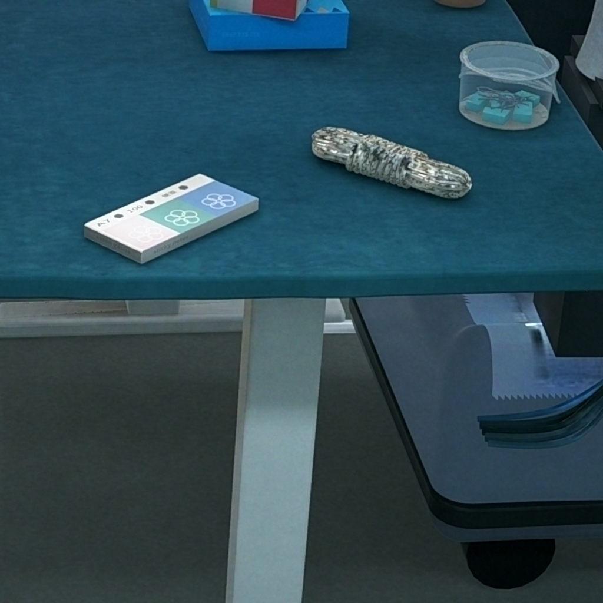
The actual distance between the surface at (378, 96) and the flat box located at (137, 241) is close to 0.49 m.
Taking depth into account, the surface at (215, 222) and the surface at (537, 169) are 0.39 m apart.
The depth of the surface at (215, 222) is 2.31 m.
The surface at (168, 145) appears at a camera distance of 2.48 m.
The photo places the flat box located at (137, 241) at a depth of 2.25 m.
